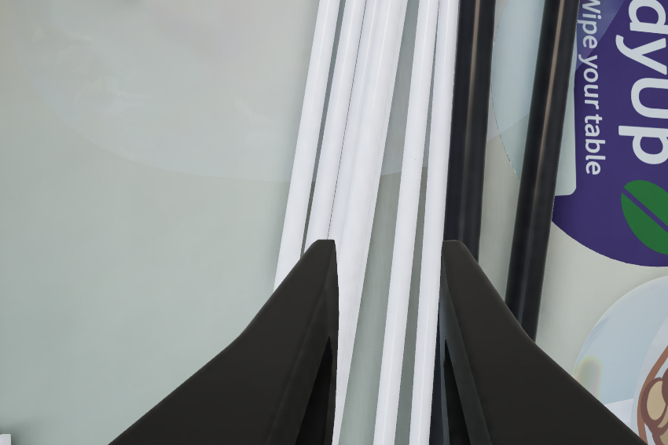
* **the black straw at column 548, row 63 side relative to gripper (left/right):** right
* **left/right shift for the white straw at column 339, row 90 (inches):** left 0.7
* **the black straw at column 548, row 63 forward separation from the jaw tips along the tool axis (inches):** 5.5
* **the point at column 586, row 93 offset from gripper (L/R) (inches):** right 2.5
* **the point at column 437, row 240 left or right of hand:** right
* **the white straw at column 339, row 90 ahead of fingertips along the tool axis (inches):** 4.7
